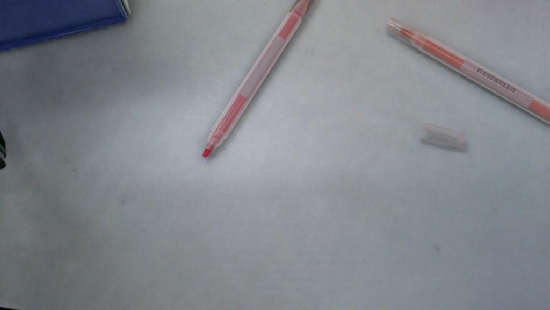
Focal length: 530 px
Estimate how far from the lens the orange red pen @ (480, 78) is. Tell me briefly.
I'd estimate 34.1 cm.
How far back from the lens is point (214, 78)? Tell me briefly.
Approximately 35.1 cm.
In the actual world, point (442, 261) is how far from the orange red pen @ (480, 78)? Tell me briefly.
Around 12.1 cm, point to point.
